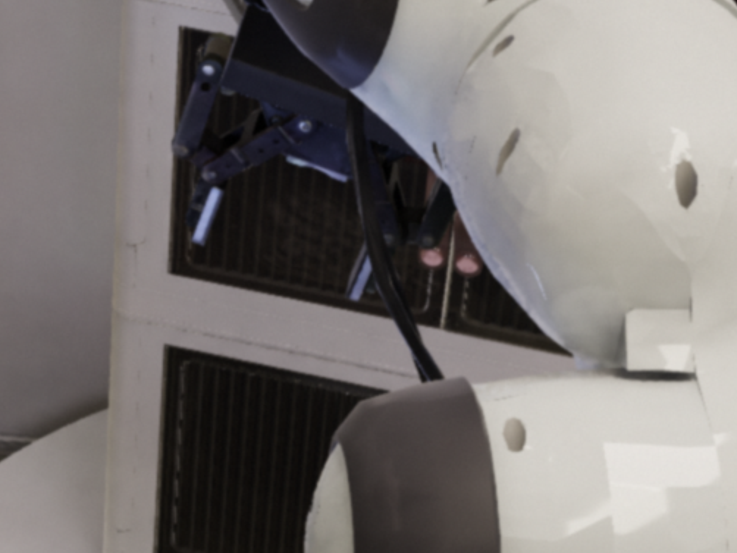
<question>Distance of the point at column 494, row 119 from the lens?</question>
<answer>0.86m</answer>
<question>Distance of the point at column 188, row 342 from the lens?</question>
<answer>2.01m</answer>
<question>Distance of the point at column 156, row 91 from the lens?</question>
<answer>1.89m</answer>
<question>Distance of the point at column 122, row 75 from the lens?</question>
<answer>1.90m</answer>
